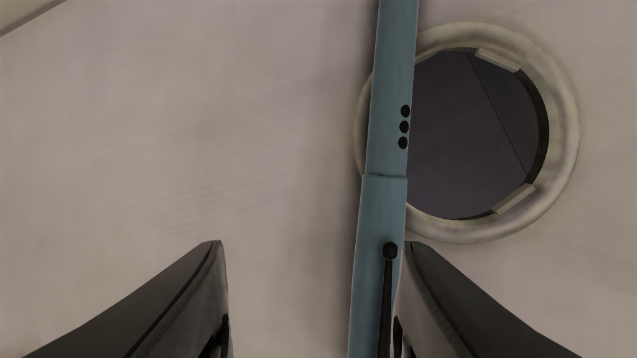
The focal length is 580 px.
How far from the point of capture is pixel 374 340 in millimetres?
167

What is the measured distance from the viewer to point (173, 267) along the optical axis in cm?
7.9

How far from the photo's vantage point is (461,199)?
0.922 m

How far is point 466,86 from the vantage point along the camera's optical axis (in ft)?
2.988

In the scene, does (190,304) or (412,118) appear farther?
(412,118)

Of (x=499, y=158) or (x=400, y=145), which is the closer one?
(x=400, y=145)

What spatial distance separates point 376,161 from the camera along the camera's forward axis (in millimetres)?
167

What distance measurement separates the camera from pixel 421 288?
7.1 centimetres

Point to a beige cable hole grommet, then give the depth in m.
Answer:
[558,166], 0.176 m

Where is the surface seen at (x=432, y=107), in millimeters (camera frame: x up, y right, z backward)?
(113, 181, -917)

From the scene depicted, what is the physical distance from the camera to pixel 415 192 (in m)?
0.927

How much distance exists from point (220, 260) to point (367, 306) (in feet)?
0.286

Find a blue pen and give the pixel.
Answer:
(385, 122)

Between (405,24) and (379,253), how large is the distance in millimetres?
67

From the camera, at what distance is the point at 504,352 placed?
54 mm

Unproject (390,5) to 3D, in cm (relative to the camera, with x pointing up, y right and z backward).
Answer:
(5.0, 2.1, -16.6)

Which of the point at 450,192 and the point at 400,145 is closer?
the point at 400,145

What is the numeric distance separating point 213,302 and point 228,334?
11 mm

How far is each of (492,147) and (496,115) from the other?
0.168ft
